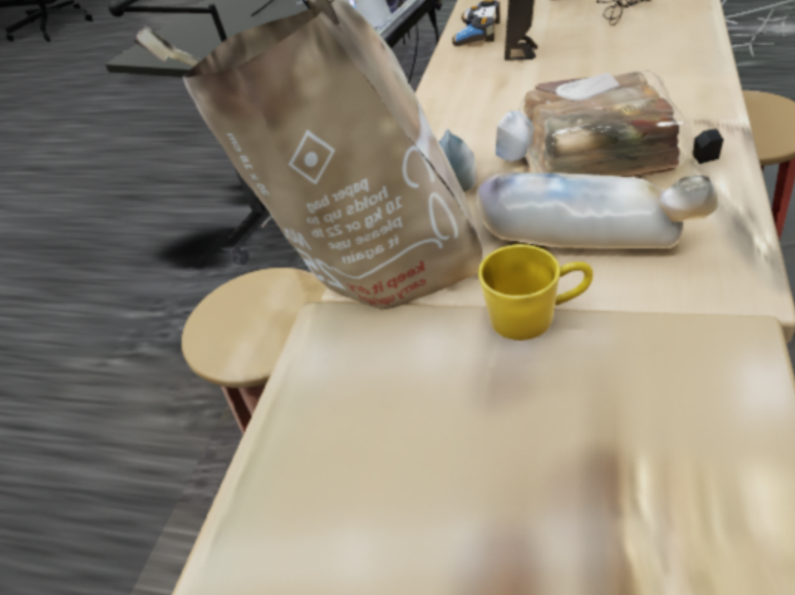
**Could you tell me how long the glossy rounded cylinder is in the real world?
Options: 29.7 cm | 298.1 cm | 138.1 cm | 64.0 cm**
29.7 cm

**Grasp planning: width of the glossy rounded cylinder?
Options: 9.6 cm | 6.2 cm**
9.6 cm

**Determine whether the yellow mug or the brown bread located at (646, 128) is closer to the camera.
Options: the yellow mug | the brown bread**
the yellow mug

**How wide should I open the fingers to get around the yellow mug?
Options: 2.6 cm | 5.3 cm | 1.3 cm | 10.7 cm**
10.7 cm

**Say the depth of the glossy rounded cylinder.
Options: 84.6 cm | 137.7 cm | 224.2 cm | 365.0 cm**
84.6 cm

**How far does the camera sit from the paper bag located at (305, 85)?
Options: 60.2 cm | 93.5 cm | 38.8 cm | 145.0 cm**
60.2 cm

